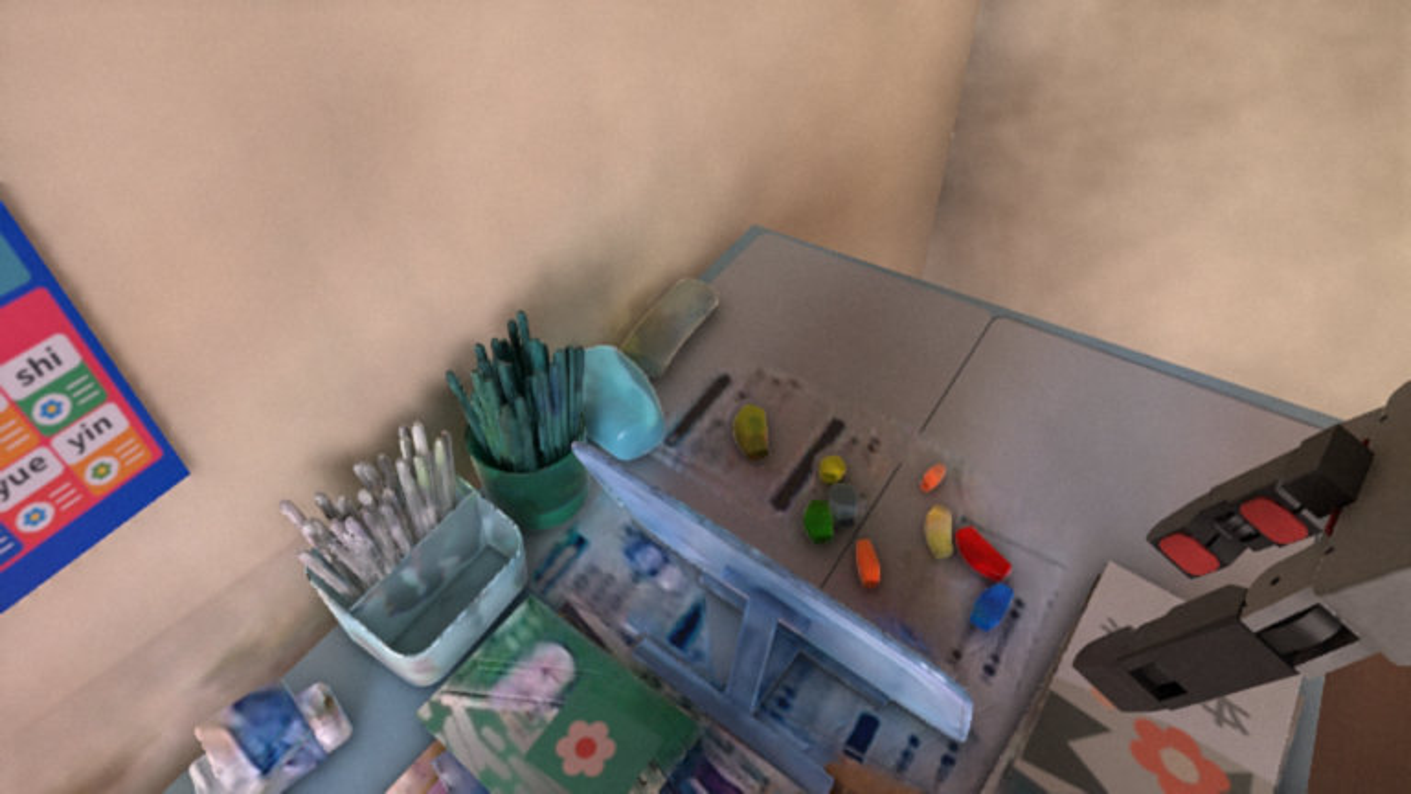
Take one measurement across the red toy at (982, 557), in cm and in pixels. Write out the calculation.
True size: about 5.7 cm
Edges: (957, 532), (1004, 579)
Size in the image = sqrt((1004 - 957)^2 + (579 - 532)^2) = 66 px
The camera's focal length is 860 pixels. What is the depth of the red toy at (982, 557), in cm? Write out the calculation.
Depth = focal length * true size / size in the image = 860 * 5.7 / 66 = 74.3 cm
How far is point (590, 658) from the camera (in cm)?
67.8
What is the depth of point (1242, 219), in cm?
164.0
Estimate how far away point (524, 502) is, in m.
0.757
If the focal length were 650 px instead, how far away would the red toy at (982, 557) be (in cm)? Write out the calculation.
Depth = focal length * true size / size in the image = 650 * 5.7 / 66 = 56.1 cm
